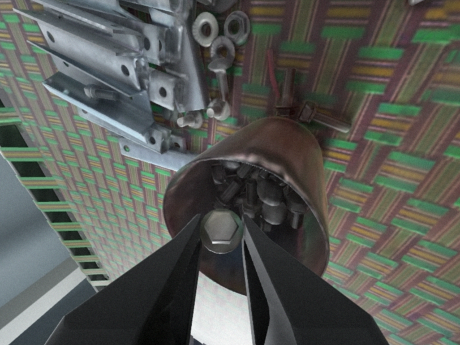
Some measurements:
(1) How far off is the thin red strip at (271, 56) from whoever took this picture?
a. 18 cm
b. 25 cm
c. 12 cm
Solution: a
